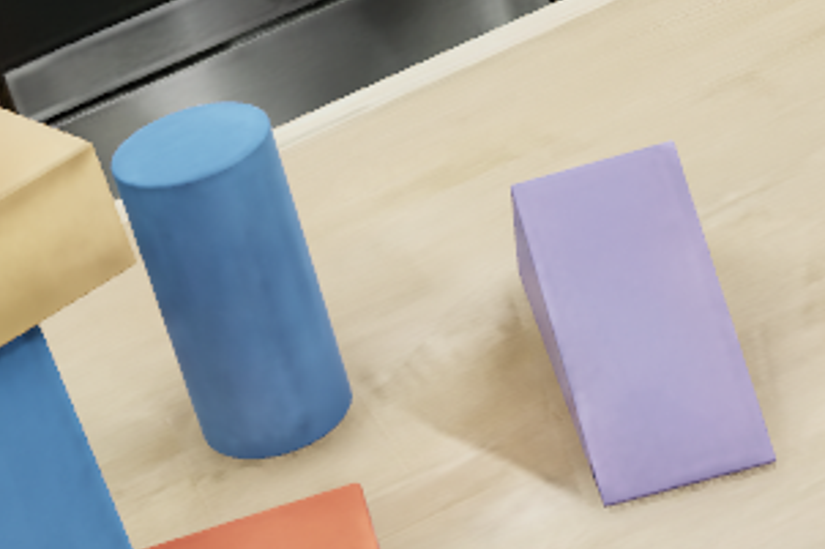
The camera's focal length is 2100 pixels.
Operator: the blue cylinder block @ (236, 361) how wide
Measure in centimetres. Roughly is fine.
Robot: 4
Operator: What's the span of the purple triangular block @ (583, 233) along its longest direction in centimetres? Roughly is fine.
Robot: 7
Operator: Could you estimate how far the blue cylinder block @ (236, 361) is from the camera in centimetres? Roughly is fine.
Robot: 49
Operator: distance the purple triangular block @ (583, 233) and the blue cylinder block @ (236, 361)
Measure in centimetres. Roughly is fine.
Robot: 9
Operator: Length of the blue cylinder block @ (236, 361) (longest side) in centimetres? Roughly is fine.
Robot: 8
